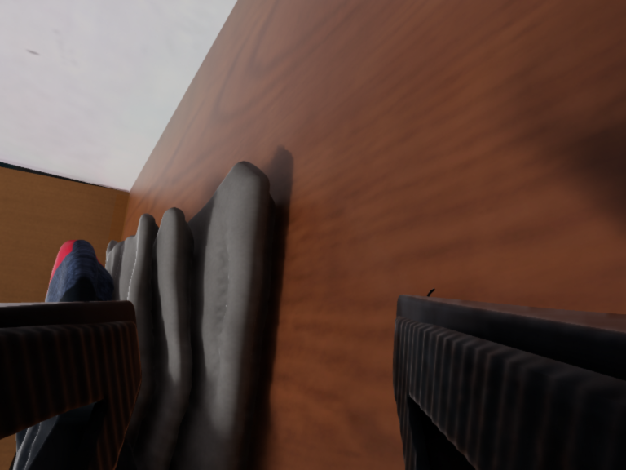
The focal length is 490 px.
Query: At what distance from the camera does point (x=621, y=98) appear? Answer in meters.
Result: ~0.111 meters.
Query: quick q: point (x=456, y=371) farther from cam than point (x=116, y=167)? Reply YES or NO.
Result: NO.
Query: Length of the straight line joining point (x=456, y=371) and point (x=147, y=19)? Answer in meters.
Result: ~0.531 meters.
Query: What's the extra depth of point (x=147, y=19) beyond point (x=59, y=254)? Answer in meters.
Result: ~0.157 meters.
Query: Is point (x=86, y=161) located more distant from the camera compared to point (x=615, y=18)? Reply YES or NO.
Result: YES.
